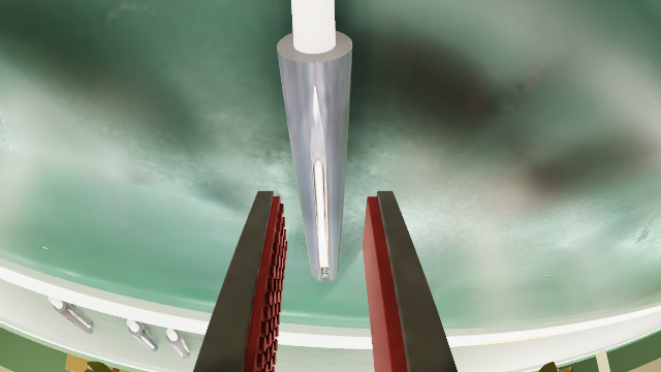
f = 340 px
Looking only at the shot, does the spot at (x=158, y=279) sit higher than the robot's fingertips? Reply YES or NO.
NO

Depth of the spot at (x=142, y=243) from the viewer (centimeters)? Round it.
15 cm

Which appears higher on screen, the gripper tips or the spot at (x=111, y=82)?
the spot at (x=111, y=82)

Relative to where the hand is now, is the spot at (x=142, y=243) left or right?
left

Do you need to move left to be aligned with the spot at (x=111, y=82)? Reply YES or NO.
YES

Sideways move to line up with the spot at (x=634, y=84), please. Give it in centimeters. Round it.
right by 10 cm

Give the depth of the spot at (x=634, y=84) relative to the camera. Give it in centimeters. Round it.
8 cm

